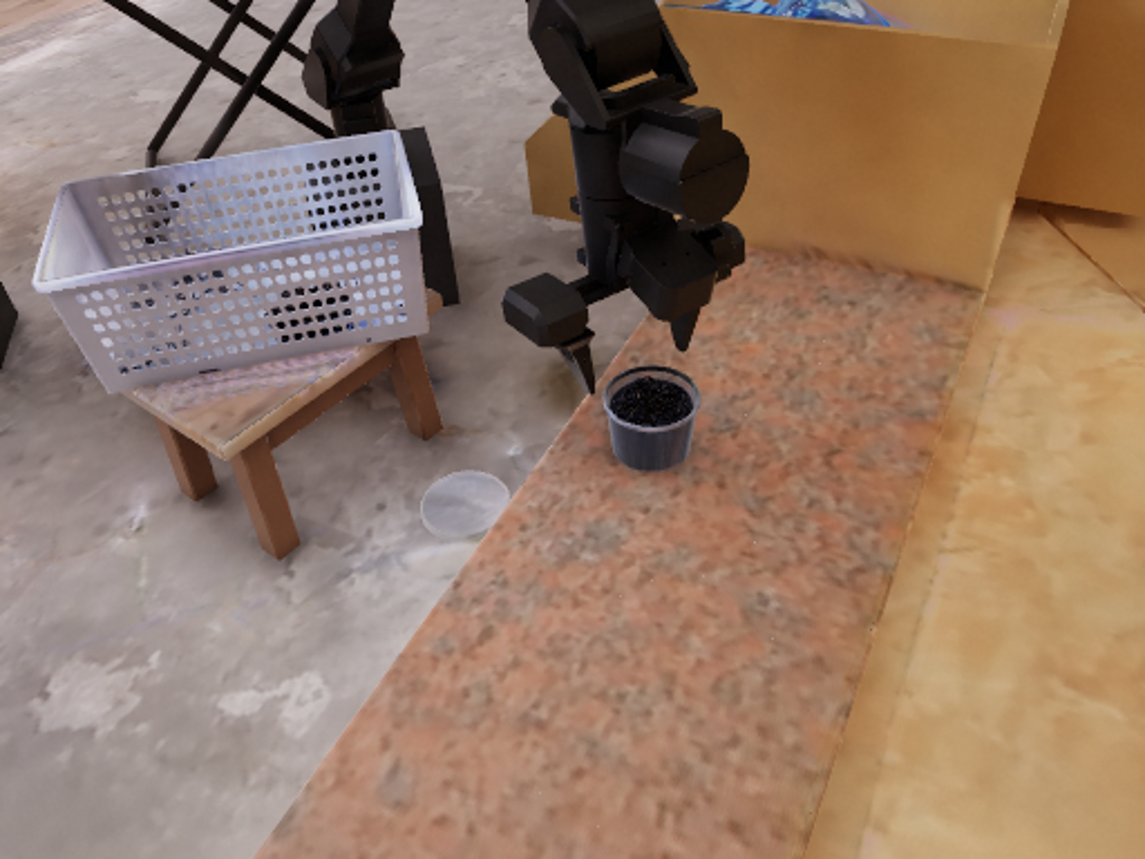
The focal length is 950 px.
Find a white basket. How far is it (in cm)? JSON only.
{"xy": [90, 287], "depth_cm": 69.4}
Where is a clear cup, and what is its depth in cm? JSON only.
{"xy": [640, 455], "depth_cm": 76.6}
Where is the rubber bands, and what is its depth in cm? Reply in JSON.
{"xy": [631, 399], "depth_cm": 77.3}
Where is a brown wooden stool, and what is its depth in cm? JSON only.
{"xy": [229, 414], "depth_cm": 73.3}
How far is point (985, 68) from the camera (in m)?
0.80
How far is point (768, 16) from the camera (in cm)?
84.9
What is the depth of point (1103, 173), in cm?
101.6
